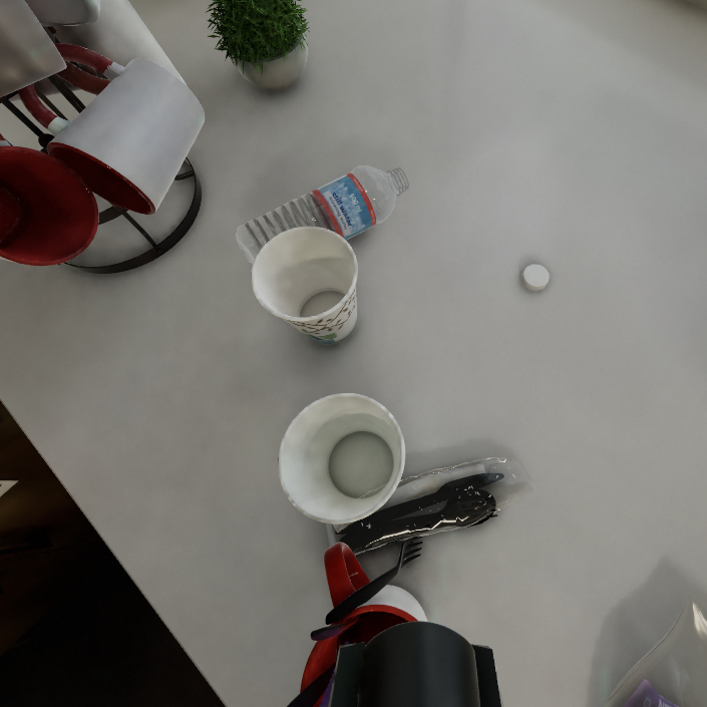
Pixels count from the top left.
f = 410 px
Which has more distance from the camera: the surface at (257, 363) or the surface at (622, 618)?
Measured from the camera, the farther of the surface at (622, 618) and the surface at (257, 363) is the surface at (257, 363).

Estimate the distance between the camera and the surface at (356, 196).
From the look of it, the surface at (356, 196) is 42.2 centimeters from the camera.

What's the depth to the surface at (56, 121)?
In camera coordinates, the surface at (56, 121) has a depth of 35.2 centimeters.

